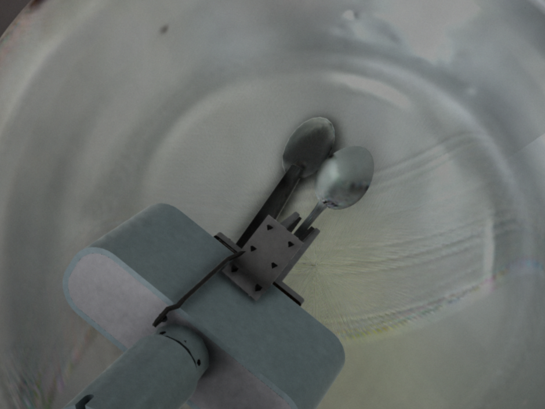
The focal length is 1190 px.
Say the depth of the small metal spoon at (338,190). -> Maybe 32.6 inches.
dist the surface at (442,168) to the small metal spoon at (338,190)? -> I'd say 3.9 inches.
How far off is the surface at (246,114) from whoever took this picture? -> About 35.1 inches from the camera.
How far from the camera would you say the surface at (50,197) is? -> 32.7 inches, roughly.
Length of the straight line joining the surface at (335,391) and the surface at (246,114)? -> It comes to 8.5 inches.
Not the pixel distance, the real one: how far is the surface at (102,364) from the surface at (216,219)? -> ~5.3 inches
